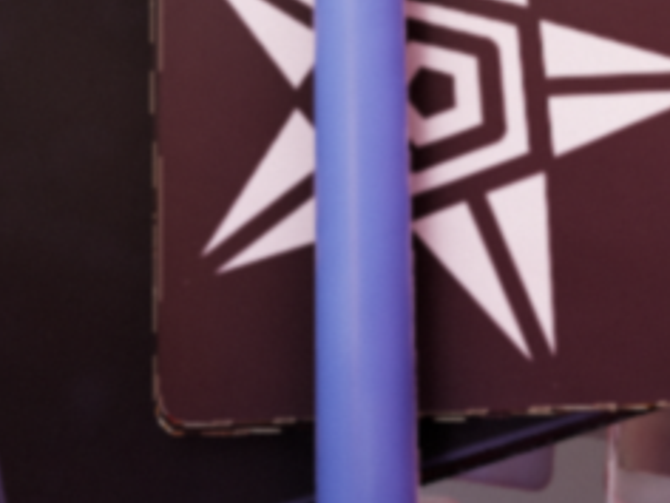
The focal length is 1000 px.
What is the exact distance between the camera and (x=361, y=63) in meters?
0.095

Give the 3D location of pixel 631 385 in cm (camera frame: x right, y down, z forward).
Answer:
(2.9, 1.3, 10.0)

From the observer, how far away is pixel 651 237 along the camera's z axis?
0.336 ft

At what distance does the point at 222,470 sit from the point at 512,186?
0.134 ft

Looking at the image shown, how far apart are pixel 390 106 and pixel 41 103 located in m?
0.040

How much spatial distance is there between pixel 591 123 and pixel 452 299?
24 millimetres

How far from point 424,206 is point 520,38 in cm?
2.1

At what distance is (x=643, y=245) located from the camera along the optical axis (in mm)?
102

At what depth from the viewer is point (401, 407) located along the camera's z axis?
3.61 inches

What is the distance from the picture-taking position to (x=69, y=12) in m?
0.111

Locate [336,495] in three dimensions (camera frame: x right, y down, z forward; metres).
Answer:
(0.000, 0.021, 0.090)

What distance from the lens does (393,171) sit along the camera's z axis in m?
0.094

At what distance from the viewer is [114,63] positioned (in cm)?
10.9

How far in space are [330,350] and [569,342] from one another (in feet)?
0.082

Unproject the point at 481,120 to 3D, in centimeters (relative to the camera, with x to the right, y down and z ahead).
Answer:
(1.6, -1.4, 10.5)

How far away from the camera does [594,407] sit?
10.1 cm

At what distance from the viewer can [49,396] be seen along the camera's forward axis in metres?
0.103
